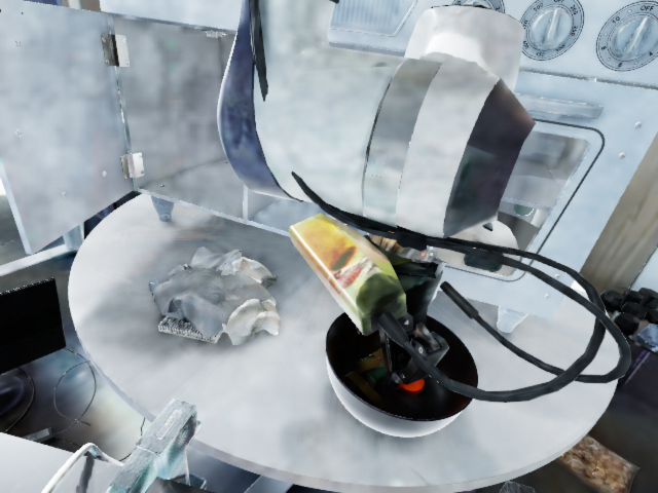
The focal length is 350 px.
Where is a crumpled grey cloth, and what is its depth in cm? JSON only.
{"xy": [210, 281], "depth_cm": 46.7}
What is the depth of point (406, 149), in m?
0.170
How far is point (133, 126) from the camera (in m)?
0.642
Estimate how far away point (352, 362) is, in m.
0.456
